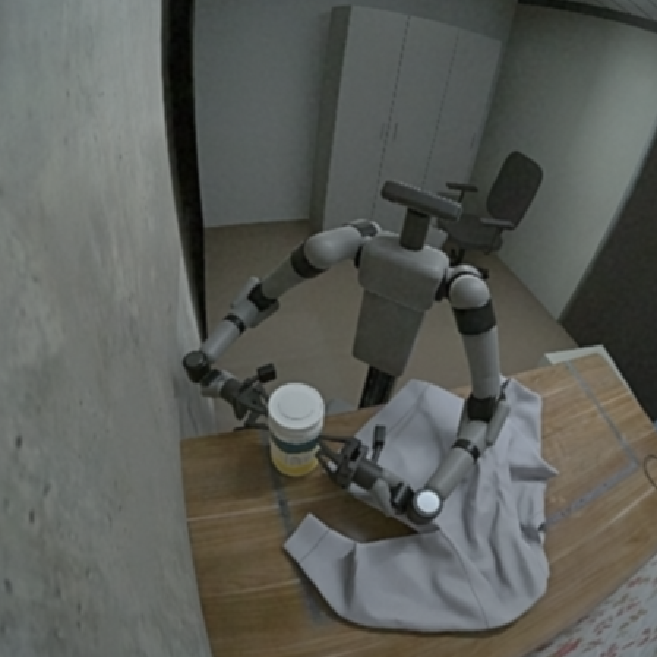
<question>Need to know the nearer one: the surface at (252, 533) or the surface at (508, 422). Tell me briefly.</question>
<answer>That's the surface at (252, 533).</answer>
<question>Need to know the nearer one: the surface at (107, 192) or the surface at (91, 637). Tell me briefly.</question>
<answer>That's the surface at (91, 637).</answer>
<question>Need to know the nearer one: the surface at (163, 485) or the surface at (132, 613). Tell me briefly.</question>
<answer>That's the surface at (132, 613).</answer>
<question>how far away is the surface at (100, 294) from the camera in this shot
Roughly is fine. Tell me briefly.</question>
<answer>Estimated at 0.46 m.</answer>
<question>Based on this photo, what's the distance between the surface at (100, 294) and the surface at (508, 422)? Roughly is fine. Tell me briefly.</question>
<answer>Just about 0.93 m.</answer>
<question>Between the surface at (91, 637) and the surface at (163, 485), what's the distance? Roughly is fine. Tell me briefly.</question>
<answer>Roughly 0.42 m.</answer>
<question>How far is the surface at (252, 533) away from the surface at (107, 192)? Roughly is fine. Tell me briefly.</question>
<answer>Approximately 0.70 m.</answer>
